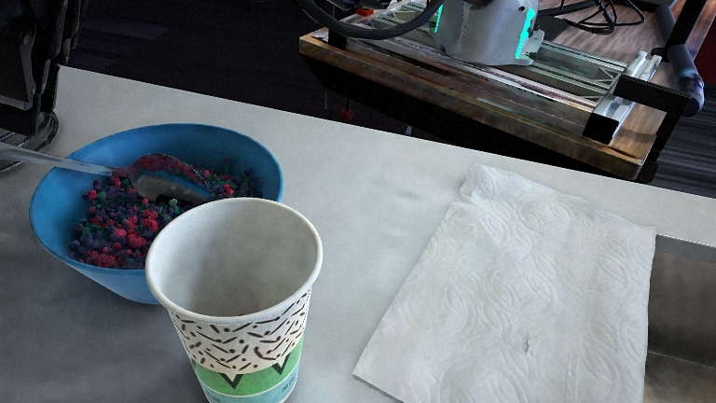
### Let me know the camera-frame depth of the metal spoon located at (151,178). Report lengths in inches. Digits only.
15.9

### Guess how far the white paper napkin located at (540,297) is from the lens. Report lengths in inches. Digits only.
15.4

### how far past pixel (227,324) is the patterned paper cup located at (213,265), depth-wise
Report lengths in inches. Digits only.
3.2

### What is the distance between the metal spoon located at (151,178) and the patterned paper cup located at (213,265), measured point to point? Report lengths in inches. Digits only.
5.6

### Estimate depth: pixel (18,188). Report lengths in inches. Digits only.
17.8

